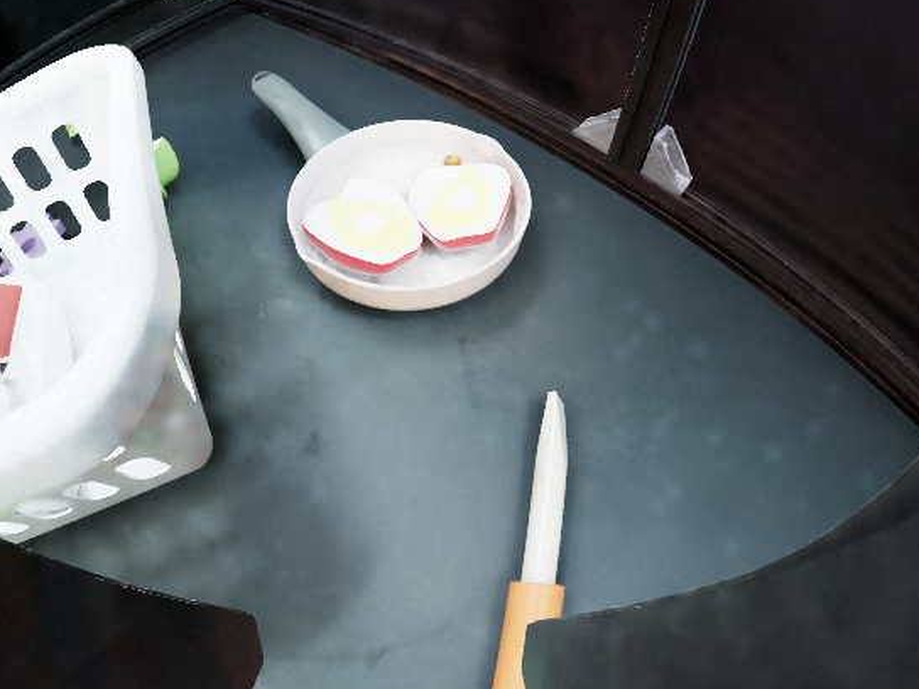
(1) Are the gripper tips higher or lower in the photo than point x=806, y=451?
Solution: Lower.
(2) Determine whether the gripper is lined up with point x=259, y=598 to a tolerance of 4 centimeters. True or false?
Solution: False.
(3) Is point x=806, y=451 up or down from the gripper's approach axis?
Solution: Down.
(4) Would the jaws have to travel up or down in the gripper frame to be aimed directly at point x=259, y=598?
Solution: Down.
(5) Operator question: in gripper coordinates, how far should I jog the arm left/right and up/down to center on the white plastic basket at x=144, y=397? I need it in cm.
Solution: Left 5.7 centimeters; up 3.4 centimeters.
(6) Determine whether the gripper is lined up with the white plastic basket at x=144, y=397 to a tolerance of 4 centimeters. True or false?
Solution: False.
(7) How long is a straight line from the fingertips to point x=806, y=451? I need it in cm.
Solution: ~22.8 centimeters.
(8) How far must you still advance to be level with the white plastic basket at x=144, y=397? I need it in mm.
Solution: ~30 millimeters.
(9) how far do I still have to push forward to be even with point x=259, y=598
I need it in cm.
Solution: ~8.6 centimeters.
